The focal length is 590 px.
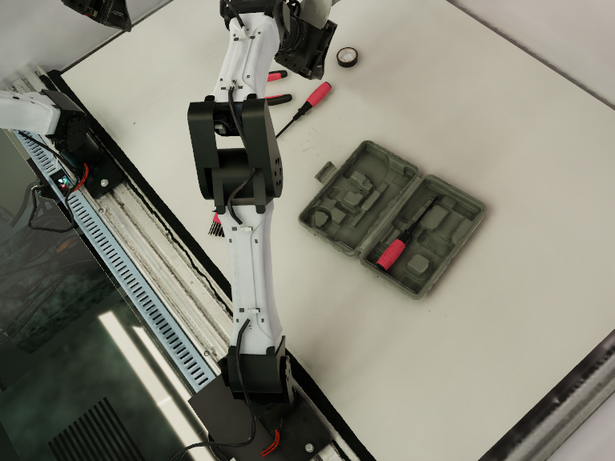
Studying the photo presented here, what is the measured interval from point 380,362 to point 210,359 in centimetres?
26.6

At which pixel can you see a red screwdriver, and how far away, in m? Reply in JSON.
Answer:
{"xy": [319, 97], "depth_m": 1.119}

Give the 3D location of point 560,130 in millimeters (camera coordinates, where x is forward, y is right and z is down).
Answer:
(1032, 439, -175)

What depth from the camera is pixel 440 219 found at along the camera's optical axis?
0.97 m

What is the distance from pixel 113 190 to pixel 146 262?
0.17 m

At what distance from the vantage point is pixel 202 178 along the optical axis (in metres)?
0.70

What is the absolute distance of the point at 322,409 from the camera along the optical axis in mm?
873

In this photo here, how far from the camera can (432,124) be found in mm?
1075

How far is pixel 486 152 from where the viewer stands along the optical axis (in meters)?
1.03

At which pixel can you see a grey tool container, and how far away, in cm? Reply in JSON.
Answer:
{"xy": [338, 216], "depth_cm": 99.7}

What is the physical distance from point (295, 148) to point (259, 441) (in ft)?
1.69

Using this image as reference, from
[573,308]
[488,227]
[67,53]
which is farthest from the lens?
[67,53]

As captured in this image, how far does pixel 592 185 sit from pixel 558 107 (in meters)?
0.17

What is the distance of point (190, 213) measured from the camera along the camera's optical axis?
1.06 metres

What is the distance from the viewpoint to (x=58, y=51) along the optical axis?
1.30m

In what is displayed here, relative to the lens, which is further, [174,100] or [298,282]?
[174,100]

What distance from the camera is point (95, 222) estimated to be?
1078 mm

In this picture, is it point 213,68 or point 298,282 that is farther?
point 213,68

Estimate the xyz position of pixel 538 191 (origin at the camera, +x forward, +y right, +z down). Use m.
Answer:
(0.985, 0.383, -0.064)
